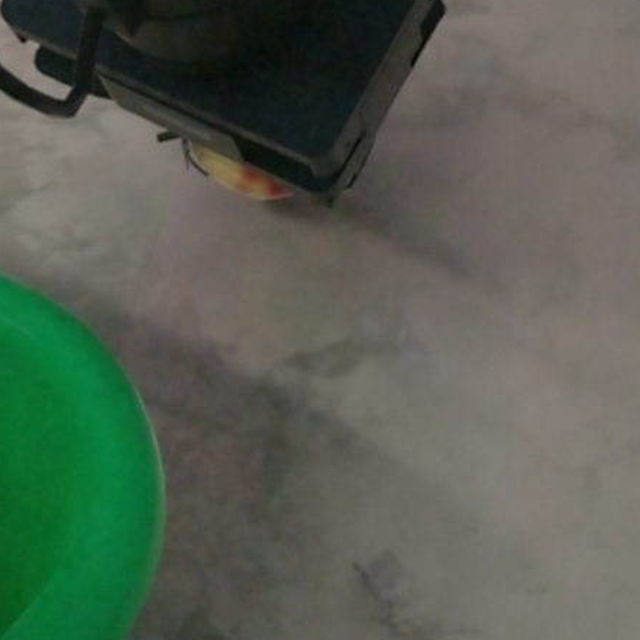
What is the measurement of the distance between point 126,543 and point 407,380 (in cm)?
17.6

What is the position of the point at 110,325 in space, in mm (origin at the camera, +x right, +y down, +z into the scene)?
(-63, 2, 476)

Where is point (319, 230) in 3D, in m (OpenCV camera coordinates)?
(0.000, -0.028, 0.505)

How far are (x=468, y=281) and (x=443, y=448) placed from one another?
0.215ft

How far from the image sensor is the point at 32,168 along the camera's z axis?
52.3cm

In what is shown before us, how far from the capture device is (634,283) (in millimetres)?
490

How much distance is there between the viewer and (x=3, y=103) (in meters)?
0.546

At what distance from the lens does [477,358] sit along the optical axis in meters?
0.469

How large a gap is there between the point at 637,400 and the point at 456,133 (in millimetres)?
124

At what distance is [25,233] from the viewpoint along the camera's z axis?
1.648 ft

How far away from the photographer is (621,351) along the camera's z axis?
472mm

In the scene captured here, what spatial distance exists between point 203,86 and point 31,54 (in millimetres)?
188

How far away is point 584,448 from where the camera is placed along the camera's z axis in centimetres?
44.7

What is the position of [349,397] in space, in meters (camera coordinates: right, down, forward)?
(0.008, 0.022, 0.458)

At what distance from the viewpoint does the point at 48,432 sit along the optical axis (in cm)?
33.9

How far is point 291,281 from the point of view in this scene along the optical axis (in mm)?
489
